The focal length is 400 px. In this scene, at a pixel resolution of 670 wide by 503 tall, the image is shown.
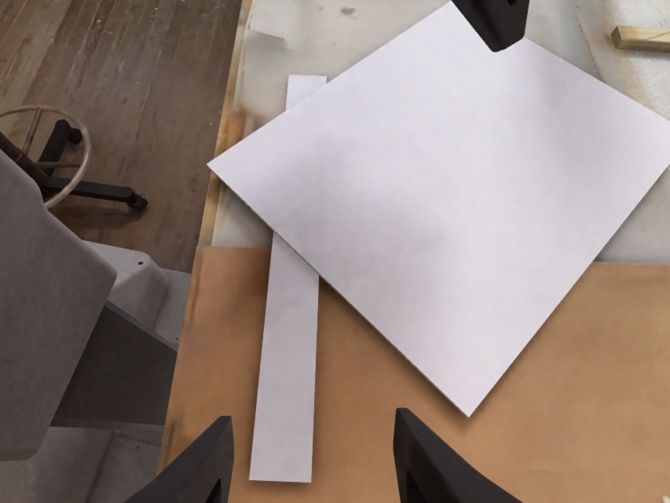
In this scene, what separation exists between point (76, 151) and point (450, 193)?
147.0cm

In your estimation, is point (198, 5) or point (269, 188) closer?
point (269, 188)

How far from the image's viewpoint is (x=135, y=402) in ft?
1.58

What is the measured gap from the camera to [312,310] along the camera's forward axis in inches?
7.11

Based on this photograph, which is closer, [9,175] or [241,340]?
[241,340]

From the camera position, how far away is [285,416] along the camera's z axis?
0.524ft

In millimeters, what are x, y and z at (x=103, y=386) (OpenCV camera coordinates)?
(-243, 141, 404)

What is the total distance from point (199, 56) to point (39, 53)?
623mm

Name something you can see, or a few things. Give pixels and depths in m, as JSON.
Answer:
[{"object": "white strip", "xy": [294, 427], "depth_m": 0.158}, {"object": "small wooden block", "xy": [660, 40], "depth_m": 0.271}, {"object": "white rectangular sheet", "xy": [440, 262], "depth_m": 0.193}]

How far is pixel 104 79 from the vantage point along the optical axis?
144.6 centimetres

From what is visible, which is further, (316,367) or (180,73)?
(180,73)

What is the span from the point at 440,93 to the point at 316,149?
8.8 cm

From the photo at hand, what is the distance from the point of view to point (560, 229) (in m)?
0.21

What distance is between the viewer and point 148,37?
5.098 ft

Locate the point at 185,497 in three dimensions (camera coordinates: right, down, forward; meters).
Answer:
(-0.027, 0.044, 0.070)

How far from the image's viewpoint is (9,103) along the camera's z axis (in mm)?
1377

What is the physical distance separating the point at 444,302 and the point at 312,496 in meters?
0.10

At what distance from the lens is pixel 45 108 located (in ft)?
3.60
